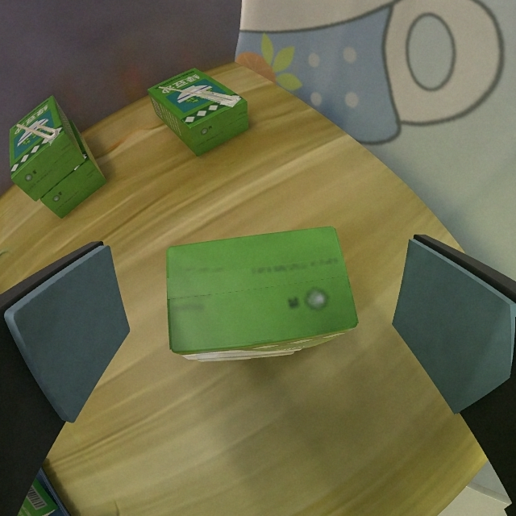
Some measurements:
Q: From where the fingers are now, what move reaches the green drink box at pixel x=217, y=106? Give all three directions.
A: 37 mm left, then 91 mm up, then 188 mm forward
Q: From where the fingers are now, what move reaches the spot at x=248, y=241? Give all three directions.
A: 4 mm left, then 6 mm up, then 27 mm forward
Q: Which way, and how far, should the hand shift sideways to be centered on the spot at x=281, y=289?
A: 7 mm right
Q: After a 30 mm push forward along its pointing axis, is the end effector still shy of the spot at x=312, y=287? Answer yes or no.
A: No
